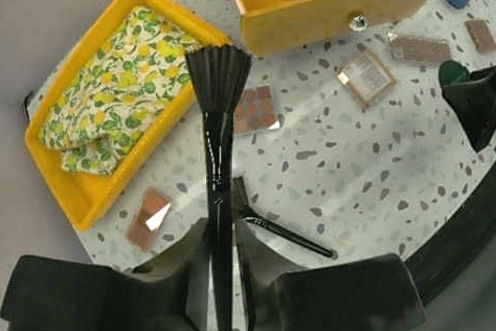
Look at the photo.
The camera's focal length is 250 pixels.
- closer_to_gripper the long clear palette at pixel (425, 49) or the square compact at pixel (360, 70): The square compact
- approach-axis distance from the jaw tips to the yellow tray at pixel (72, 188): 18.7 cm
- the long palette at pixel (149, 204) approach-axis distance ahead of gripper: 15.2 cm
